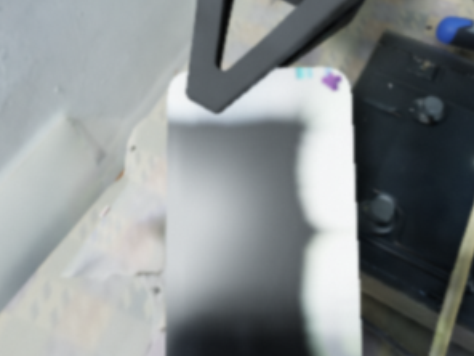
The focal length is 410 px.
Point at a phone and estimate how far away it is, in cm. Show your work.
Pixel: (244, 271)
Edges: (166, 291), (358, 291)
Apparent span = 358 - 166 = 192 px
Physical span ≈ 7.0 cm
Depth = focal length * physical span / apparent span = 410 * 7.0 / 192 = 14.9 cm
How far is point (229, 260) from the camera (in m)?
0.151
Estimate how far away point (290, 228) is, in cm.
15.1
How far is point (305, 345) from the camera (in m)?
0.148
